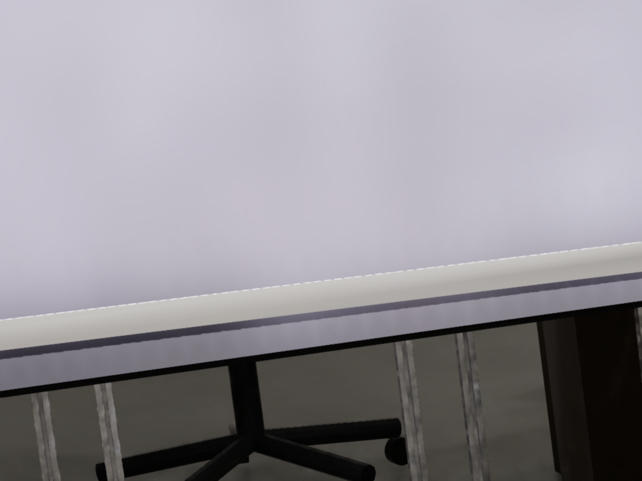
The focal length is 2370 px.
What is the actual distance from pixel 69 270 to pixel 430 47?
0.422 meters

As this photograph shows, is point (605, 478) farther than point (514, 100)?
Yes

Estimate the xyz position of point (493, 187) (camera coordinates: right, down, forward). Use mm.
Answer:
(174, -53, 2390)

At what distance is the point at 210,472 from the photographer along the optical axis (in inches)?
171.99

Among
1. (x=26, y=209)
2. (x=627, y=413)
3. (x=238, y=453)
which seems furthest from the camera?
(x=238, y=453)

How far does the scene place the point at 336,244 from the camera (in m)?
2.382

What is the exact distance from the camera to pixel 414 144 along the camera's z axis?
2376 millimetres

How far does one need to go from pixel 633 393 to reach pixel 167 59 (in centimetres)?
168.7

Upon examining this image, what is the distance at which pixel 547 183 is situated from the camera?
239.6cm

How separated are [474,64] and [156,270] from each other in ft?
1.244

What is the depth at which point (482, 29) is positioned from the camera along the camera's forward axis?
2.368 meters

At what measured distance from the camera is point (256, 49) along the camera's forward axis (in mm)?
2348

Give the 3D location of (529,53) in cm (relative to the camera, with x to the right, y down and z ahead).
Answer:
(20.9, -18.7, 237.7)

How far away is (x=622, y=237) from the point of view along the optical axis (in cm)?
241.1

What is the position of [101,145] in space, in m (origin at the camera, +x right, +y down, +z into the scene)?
(-0.217, -0.094, 2.344)

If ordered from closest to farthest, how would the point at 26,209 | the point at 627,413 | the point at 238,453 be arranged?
the point at 26,209
the point at 627,413
the point at 238,453

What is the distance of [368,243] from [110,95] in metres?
0.299

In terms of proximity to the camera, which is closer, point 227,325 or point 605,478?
point 227,325

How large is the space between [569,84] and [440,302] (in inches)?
10.05

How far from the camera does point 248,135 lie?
235.8 cm

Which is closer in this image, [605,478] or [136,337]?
[136,337]

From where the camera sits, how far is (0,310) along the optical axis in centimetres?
235.5

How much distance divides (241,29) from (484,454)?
1.990m
